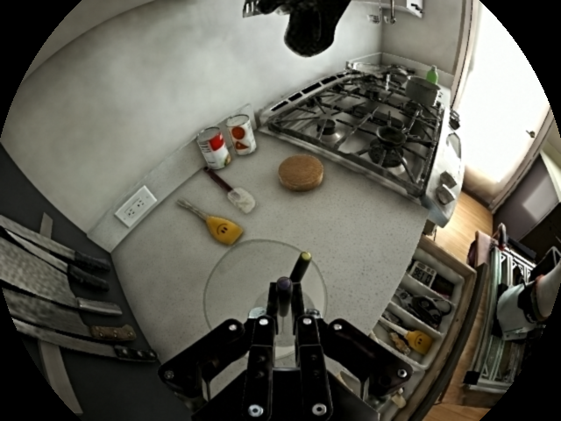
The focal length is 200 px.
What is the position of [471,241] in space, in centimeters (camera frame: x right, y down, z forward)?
(163.6, 26.7, 114.1)

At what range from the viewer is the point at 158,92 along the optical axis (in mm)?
384

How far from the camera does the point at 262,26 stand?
466 millimetres

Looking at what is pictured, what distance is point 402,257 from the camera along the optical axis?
1.170 feet

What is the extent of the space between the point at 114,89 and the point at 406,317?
897 millimetres

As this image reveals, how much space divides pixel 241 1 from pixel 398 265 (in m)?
0.83

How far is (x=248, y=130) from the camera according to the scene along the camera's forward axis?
0.55 meters

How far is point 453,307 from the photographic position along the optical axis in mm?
347

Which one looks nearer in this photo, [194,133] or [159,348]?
[159,348]

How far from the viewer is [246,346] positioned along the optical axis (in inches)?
3.96

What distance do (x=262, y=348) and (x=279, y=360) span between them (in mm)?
275

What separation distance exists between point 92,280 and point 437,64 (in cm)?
212.6

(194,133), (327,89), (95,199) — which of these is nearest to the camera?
(95,199)

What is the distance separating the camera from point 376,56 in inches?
43.25

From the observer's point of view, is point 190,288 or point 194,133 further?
point 194,133

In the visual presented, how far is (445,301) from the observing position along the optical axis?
355mm

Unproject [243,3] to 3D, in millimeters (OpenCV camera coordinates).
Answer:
(-113, -629, 366)
